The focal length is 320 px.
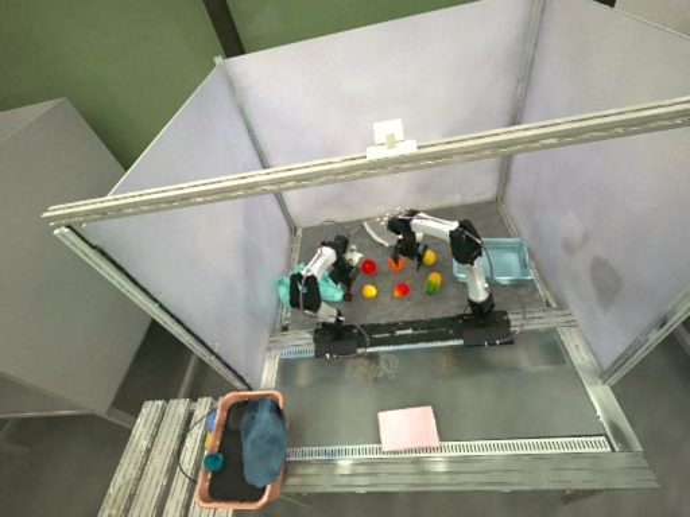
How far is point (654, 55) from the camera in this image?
76.2 centimetres

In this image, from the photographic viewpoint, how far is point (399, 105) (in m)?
1.47

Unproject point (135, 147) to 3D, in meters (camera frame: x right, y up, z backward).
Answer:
(-1.169, 0.620, -1.796)

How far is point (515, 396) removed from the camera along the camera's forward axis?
1.12m

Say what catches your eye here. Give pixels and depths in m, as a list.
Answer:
- pink rectangular block (392,423): 1.111 m

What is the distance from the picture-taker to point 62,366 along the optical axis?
4.260 ft

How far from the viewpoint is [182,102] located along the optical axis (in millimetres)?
1613

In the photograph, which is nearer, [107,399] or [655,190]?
[655,190]

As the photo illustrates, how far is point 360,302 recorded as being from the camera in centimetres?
151.4

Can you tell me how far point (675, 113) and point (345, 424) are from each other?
3.833ft

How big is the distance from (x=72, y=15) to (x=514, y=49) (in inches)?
72.27

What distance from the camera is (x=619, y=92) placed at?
0.88 m

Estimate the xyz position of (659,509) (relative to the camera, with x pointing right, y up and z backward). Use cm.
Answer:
(137.2, -109.6, -140.4)

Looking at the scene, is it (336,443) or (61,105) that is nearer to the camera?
(336,443)

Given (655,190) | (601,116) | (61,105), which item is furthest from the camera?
(61,105)

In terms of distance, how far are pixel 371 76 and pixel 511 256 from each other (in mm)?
1032

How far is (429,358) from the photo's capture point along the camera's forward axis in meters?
1.27

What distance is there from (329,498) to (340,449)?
31.32 inches
